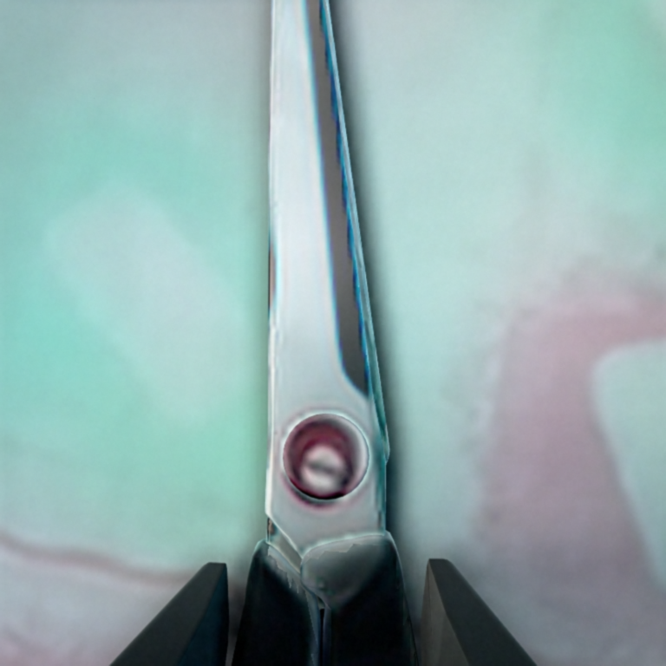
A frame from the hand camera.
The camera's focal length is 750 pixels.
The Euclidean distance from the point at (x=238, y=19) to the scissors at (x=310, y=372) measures 5.7 cm.
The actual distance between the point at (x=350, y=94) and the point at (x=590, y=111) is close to 3.7 cm.
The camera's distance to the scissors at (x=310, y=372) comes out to 10.7 cm.
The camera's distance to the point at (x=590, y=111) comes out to 11.6 cm.
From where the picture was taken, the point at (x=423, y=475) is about 11.6 cm away.
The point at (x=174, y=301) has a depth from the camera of 11.7 cm.
